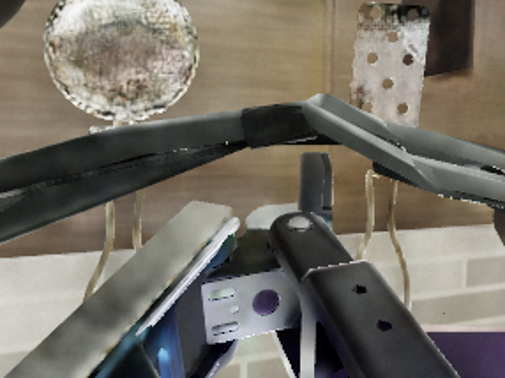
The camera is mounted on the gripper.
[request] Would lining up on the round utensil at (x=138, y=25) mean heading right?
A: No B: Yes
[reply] A
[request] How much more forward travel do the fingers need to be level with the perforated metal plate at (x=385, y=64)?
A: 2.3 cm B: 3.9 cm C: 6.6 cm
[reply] C
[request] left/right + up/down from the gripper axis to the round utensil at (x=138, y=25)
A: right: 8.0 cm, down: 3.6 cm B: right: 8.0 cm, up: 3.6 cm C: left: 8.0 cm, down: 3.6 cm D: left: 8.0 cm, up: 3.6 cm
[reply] D
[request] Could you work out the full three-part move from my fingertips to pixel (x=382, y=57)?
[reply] left: 0.2 cm, up: 1.8 cm, forward: 6.6 cm
